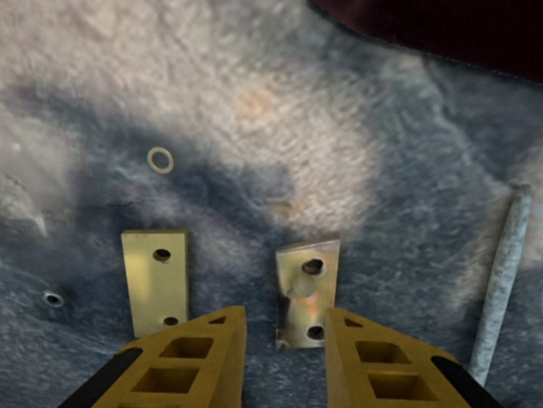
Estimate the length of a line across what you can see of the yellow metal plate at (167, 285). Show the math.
Physical size ≈ 2.8 cm
Edge pixels: (128, 283), (188, 282)
Size in pixels = √((188 - 128)² + (283 - 282)²) = 60 px
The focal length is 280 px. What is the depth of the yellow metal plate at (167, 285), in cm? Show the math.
Depth = focal length × physical size / size in pixels = 280 × 2.8 / 60 = 13.1 cm
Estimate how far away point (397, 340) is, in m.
0.069
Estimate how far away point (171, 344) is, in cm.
6.9
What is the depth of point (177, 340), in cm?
7.1
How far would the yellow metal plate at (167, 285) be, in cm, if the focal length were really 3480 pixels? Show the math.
Depth = focal length × physical size / size in pixels = 3480 × 2.8 / 60 = 162.4 cm
